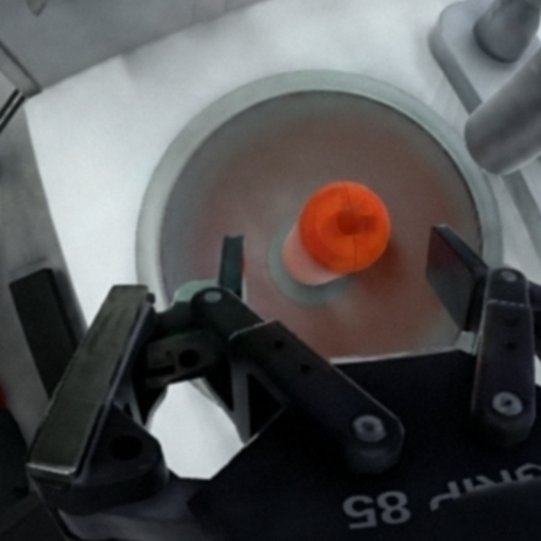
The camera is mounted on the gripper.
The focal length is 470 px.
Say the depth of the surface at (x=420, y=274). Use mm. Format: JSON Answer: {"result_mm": 240}
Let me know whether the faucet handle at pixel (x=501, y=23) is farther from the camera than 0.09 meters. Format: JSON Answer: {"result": true}
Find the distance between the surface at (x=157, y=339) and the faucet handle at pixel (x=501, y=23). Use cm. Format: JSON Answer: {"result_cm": 19.2}
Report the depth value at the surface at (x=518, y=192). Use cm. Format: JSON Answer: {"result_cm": 19.8}
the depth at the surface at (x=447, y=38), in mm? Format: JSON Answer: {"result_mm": 195}
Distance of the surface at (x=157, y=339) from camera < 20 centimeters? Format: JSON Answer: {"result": true}
